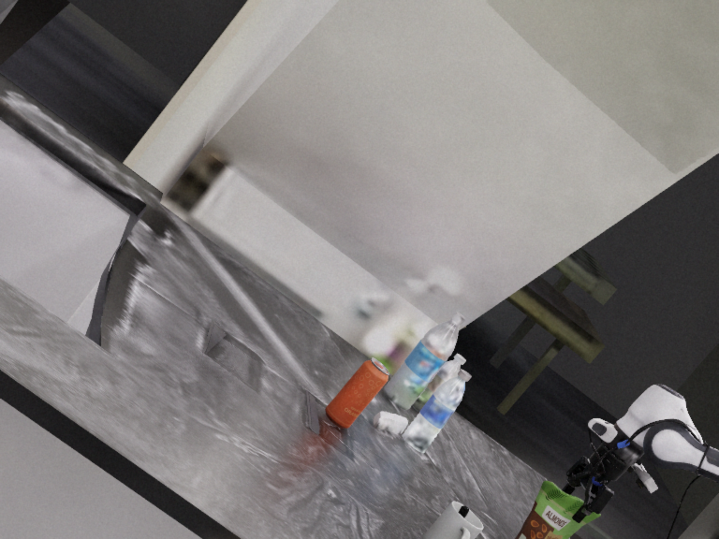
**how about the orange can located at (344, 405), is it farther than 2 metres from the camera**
yes

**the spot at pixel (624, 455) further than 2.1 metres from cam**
yes

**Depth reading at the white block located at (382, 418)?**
3.69 metres

